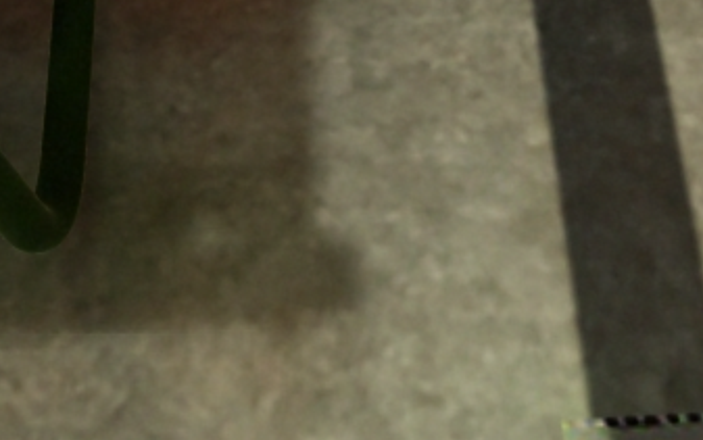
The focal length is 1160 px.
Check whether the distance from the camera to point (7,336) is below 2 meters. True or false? True
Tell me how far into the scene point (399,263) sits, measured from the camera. 0.684 meters
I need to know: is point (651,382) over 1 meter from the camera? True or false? False
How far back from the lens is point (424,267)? 0.683 meters
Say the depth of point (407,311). 0.673 meters
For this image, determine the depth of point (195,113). 0.726 meters
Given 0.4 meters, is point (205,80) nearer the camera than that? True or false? False
